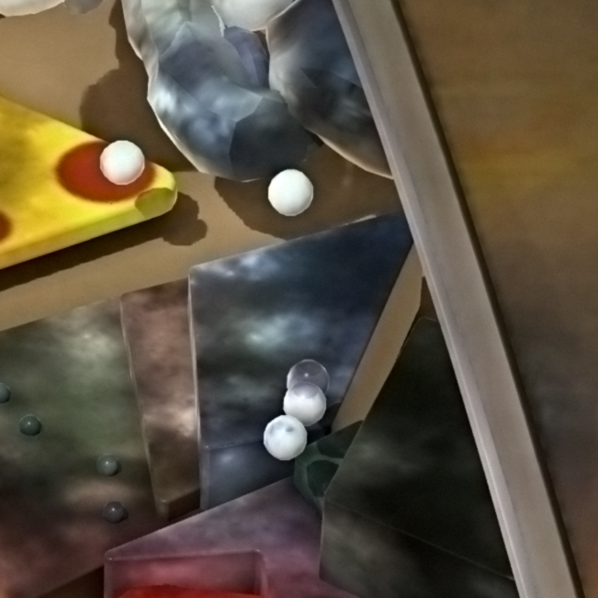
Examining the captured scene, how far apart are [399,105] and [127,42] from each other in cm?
17.7

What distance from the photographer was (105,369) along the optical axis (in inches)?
20.84

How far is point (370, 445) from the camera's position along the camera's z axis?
49.2 centimetres

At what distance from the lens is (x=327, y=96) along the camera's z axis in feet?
1.749

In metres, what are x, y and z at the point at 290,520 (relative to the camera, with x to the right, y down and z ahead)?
(-0.001, 0.028, 0.502)

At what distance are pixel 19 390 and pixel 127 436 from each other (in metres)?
0.017

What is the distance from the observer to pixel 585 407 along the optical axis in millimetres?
343

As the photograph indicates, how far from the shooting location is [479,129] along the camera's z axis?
38.2 cm

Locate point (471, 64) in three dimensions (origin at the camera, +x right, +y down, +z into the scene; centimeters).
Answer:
(1.7, -2.3, 38.3)

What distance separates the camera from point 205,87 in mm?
541

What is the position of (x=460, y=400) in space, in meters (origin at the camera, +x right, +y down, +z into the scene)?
(0.021, 0.013, 0.500)

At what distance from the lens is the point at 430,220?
1.359 ft

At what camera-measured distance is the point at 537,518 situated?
1.220 ft

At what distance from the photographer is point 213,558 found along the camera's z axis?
0.497 m

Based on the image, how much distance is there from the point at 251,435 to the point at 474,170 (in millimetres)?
124
